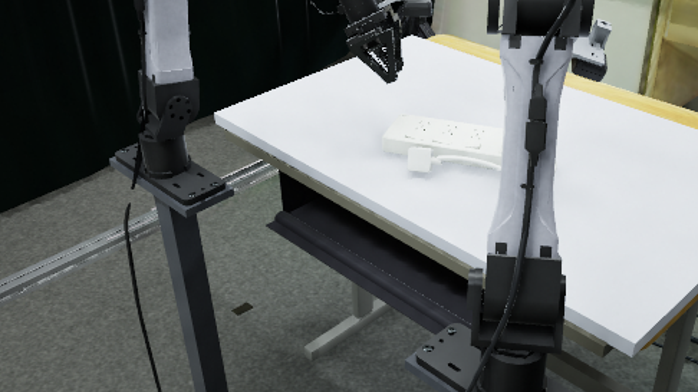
Q: How far away from the viewer does the spot at pixel 565,391 sit (metres)?
A: Around 0.75 m.
Q: Depth comparison between the spot at pixel 328,382 and the spot at pixel 300,272: which is farther?
A: The spot at pixel 300,272.
Q: Tell me the distance from the viewpoint to the spot at pixel 211,374. Use metres.
A: Around 1.35 m.
